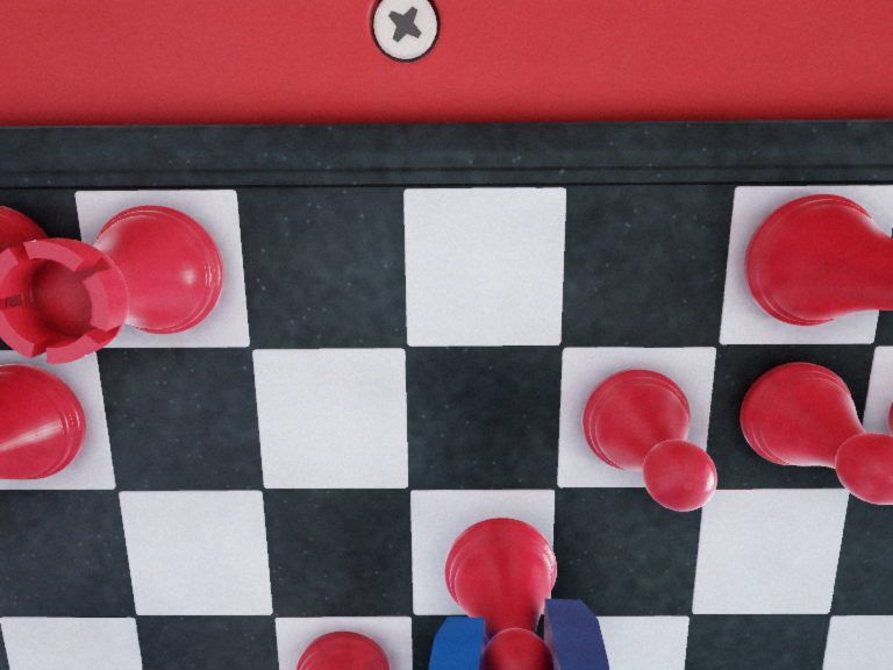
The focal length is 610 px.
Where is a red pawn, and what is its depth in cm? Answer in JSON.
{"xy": [616, 420], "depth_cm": 8.1}
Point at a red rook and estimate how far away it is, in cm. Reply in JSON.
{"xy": [173, 251], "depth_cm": 7.6}
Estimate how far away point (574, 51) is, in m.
0.084
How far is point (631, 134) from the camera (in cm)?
8.0
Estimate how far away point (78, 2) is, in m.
0.082
